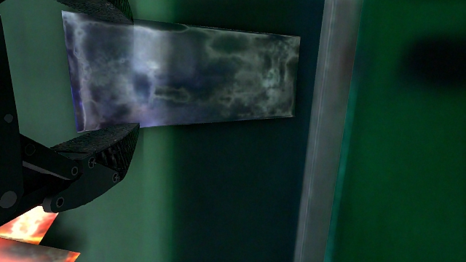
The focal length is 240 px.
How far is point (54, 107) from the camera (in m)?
0.17
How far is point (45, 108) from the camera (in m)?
0.17
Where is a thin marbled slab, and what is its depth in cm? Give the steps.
Position in the image: (158, 71)
Endpoints: (69, 71), (296, 86)
Apparent size = √((296 − 69)² + (86 − 71)²) = 227 px
Real size ≈ 19.0 cm
Distance from the camera = focal length × real size ÷ apparent size = 240 × 19.0 ÷ 227 = 20.1 cm
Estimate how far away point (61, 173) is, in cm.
10.1
